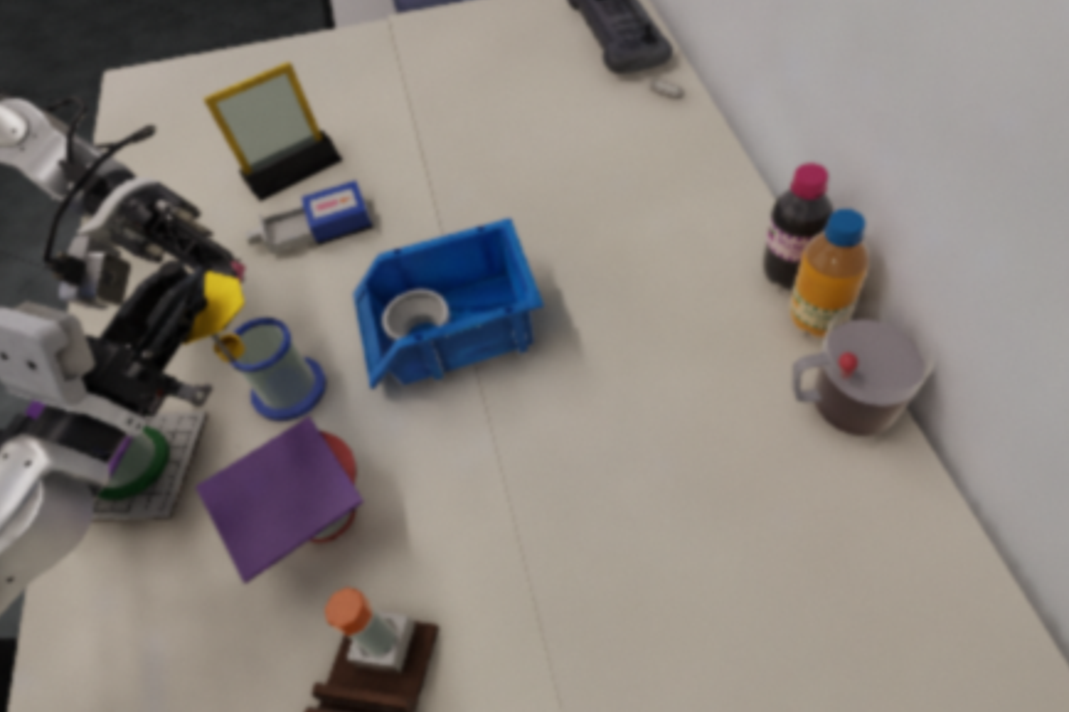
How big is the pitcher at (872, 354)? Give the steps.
Real size ≈ 12.7 cm
Opposite edges: (823, 418), (906, 312)
Size in the image = √((906 - 823)² + (418 - 312)²) = 135 px
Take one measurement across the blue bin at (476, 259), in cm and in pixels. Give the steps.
Real size ≈ 18.5 cm
Opposite edges: (359, 330), (534, 281)
Size in the image = √((534 - 359)² + (330 - 281)²) = 182 px
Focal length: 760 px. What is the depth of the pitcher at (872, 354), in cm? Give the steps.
Distance from the camera = focal length · real size / size in the image = 760 · 12.7 / 135 = 71.5 cm
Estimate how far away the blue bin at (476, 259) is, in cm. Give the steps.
Distance from the camera = focal length · real size / size in the image = 760 · 18.5 / 182 = 77.3 cm
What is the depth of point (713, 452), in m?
0.72
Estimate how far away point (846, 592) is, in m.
0.64
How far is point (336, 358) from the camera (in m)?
0.78
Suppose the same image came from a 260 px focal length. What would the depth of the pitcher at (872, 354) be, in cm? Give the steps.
Distance from the camera = focal length · real size / size in the image = 260 · 12.7 / 135 = 24.5 cm
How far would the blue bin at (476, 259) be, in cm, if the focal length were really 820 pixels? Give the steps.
Distance from the camera = focal length · real size / size in the image = 820 · 18.5 / 182 = 83.4 cm
